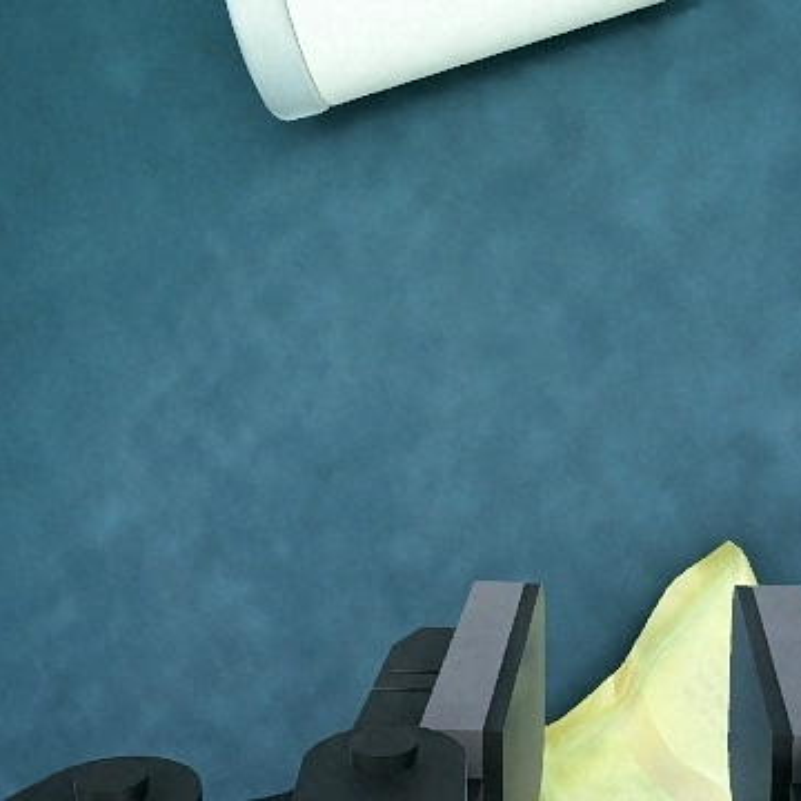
(1) how far should the hand go to the side and up or down to be in front of the spot at pixel [145, 143]
Solution: left by 13.4 cm; up by 3.5 cm
(2) What lateral correction lines the TCP up with the spot at pixel [612, 655]?
Solution: left by 0.6 cm
(3) I need the distance between the fingertips and the spot at pixel [34, 63].
Solution: about 33.8 cm
(4) How far in front of the end effector tip, along its axis, is the spot at pixel [612, 655]?
Solution: about 23.4 cm
